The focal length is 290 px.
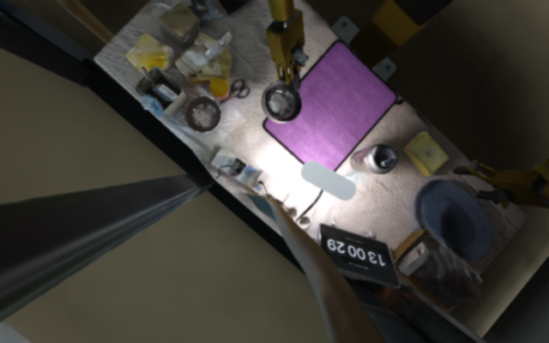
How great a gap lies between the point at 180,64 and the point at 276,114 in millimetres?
319

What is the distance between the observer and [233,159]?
0.928m

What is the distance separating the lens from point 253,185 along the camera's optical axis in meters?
0.936

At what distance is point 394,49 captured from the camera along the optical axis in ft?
3.733

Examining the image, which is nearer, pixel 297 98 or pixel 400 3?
pixel 297 98

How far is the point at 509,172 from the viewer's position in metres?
0.710

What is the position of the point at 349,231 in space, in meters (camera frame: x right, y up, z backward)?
(0.252, -0.203, -0.973)

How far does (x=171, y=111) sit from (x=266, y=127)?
299mm

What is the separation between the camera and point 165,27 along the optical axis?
0.866 m

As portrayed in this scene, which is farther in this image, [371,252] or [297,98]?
[371,252]

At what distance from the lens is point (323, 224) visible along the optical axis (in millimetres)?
966

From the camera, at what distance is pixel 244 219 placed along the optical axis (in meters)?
1.616

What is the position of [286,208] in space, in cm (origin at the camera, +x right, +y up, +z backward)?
(3.7, -11.2, -86.6)

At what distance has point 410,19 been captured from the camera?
96.0 cm

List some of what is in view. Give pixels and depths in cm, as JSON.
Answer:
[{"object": "black digital clock", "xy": [353, 255], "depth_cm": 88.7}, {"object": "opened tissue bag", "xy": [195, 59], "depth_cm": 86.2}, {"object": "desk lamp", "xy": [333, 183], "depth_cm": 72.5}]

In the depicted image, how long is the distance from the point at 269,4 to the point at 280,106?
32.6cm

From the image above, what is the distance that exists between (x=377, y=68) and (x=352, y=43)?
1.558 ft

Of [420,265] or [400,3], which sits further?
[400,3]
